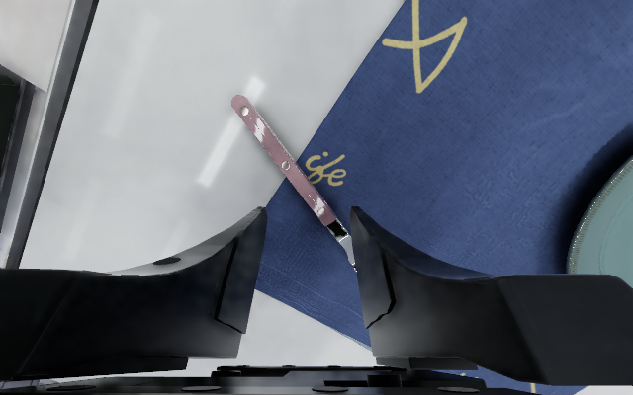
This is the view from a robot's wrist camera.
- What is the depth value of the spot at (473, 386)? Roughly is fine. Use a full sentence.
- From the viewpoint of this photo, the spot at (473, 386) is 7 centimetres away.
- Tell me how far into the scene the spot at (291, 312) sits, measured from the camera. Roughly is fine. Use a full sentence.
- As far as I can tell, the spot at (291, 312) is 23 centimetres from the camera.
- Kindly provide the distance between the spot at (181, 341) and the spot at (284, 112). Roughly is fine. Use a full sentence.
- Measured in 3D, the distance from the spot at (181, 341) to the spot at (284, 112) is 15 centimetres.
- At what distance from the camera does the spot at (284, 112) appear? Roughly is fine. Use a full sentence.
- Relative to the camera, the spot at (284, 112) sits at a depth of 17 centimetres.
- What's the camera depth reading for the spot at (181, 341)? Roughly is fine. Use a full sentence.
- The spot at (181, 341) has a depth from the camera of 6 centimetres.
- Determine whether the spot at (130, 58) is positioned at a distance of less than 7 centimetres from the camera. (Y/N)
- N
